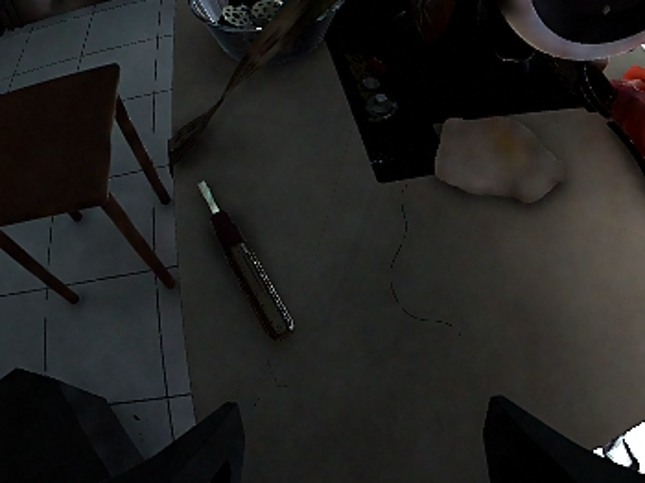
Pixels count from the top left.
How far does the stool seen at (59, 146) lie from the point of view of this shot? Answer: roughly 23.6 inches
How far does point (168, 128) lie from the point of view of this shot? Answer: roughly 47.3 inches
How far does the amber handled screwdriver seen at (273, 310) lie from the point of view of this shot? Answer: roughly 7.0 inches
